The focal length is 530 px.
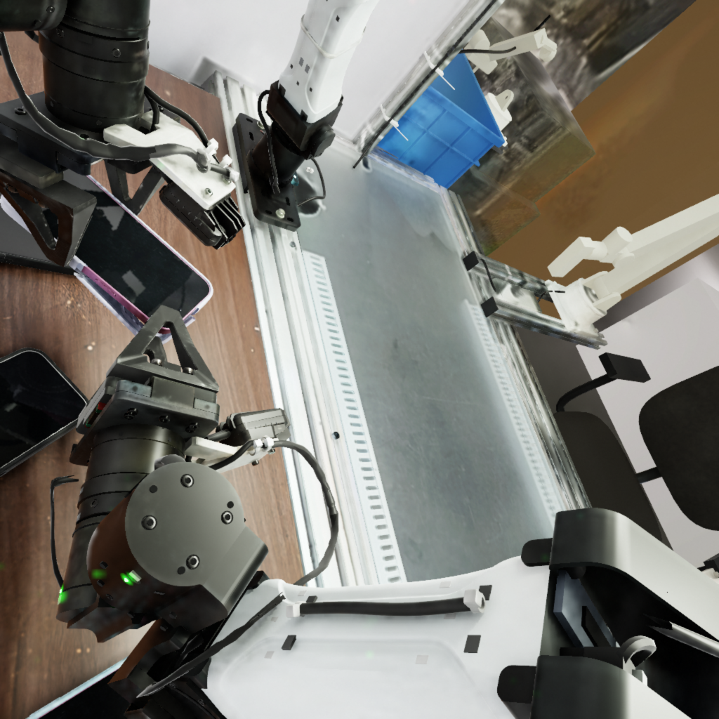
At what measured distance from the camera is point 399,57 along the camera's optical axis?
0.89 m

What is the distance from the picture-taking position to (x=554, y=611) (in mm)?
182

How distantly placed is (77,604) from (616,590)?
25.3cm

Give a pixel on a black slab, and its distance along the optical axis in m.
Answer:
(8, 465), 0.381 m

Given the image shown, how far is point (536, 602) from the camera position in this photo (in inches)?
7.31

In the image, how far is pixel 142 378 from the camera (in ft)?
1.10

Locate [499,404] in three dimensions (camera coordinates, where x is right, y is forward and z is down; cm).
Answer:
(23.5, 88.3, 7.6)

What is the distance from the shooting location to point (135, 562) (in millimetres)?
220

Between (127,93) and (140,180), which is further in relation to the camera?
(140,180)

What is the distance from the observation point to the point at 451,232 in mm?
1098

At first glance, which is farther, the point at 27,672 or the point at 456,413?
the point at 456,413

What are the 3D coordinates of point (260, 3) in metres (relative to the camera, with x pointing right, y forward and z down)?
(-0.143, 0.764, -0.515)

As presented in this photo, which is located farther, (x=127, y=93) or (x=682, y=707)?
(x=127, y=93)

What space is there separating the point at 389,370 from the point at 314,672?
1.745 feet

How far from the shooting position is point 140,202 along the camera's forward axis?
423 millimetres

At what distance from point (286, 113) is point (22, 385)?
0.43 meters

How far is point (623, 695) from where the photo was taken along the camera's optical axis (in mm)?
147

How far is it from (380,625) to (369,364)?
0.51 m
